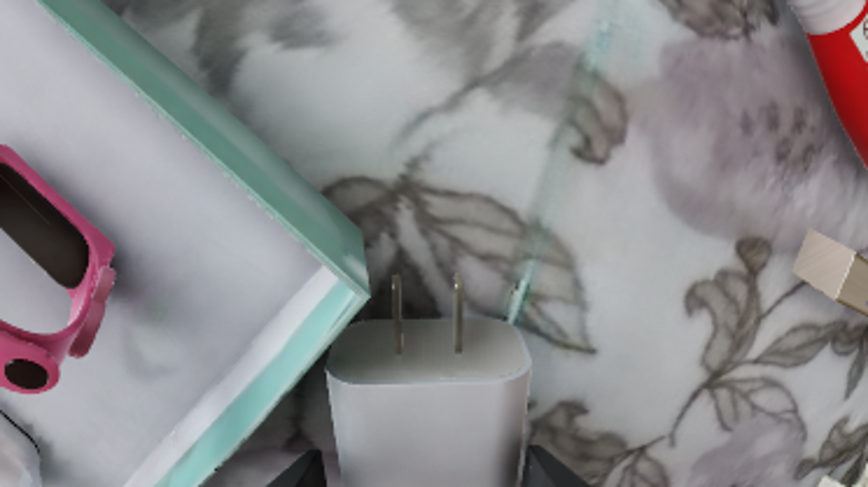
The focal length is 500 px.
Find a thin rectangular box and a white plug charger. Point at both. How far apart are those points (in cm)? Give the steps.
Thin rectangular box: at (817, 257), depth ≈ 9.8 cm
White plug charger: at (407, 404), depth ≈ 9.6 cm
Difference in the image plane ≈ 11.6 cm
Depth difference = 9.8 - 9.6 = 0.2 cm
Straight-line distance = √(difference in the image plane² + depth difference²) = √(11.6² + 0.2²) = 11.6 cm
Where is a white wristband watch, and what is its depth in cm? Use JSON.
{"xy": [12, 471], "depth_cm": 13.8}
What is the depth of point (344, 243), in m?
0.094
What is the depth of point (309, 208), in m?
0.093
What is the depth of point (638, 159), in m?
0.101
